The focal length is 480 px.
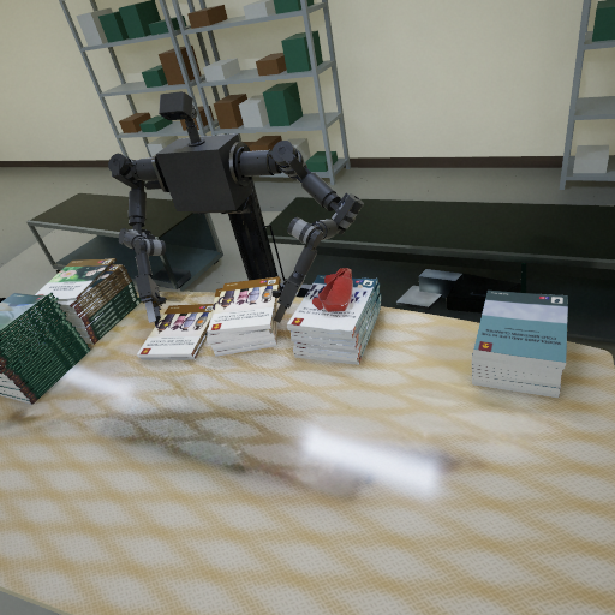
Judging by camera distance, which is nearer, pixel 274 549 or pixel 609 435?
pixel 274 549

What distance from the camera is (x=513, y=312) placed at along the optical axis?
1329 mm

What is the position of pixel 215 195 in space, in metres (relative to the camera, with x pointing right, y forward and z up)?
(-0.365, 1.917, 0.446)

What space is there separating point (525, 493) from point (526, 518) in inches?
2.30

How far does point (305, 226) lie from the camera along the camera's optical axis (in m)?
1.515

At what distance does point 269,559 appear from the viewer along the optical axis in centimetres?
103.3

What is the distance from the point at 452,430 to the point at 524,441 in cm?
16.5

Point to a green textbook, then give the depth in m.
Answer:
(16,306), 1.658 m

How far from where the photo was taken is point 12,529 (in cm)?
121.5

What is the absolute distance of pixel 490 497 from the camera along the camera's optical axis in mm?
1050

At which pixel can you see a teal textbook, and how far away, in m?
(513, 323), 1.294 m

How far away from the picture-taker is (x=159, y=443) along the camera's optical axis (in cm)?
135.1

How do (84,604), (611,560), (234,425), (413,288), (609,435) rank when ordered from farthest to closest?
(413,288) > (234,425) > (609,435) > (84,604) > (611,560)

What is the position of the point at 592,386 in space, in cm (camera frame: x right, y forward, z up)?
(72.9, 123.5, -20.1)

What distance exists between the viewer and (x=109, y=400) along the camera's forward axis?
153.4 centimetres

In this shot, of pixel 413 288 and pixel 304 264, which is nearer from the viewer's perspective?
pixel 304 264

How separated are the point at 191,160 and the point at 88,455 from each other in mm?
1112

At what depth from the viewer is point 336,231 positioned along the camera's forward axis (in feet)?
5.552

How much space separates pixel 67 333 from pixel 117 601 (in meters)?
0.957
